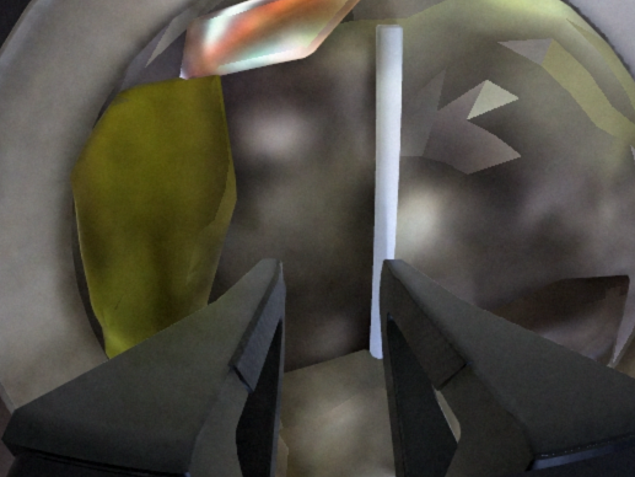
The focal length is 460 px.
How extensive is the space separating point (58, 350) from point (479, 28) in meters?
0.15

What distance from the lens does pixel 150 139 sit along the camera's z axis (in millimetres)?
100

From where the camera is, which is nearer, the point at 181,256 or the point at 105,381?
the point at 105,381

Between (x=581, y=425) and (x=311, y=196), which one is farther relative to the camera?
(x=311, y=196)

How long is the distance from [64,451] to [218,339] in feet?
0.09

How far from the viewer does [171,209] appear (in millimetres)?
103

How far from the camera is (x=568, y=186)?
4.39 inches

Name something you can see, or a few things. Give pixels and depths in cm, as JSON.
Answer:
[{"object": "yellow peelings", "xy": [154, 236], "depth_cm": 10.6}]

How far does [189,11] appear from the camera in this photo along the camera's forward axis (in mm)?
97

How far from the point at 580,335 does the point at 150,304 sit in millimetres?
122

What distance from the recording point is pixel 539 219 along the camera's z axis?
117 millimetres

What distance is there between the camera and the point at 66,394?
0.04m

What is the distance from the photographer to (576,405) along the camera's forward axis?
4.1cm

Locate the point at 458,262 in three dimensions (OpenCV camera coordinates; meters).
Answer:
(0.039, 0.007, 0.122)

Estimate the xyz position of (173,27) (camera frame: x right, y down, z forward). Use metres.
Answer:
(-0.035, -0.050, 0.099)

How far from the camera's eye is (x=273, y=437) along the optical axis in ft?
0.29

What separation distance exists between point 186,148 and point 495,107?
0.246 feet

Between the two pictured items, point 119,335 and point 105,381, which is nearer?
point 105,381
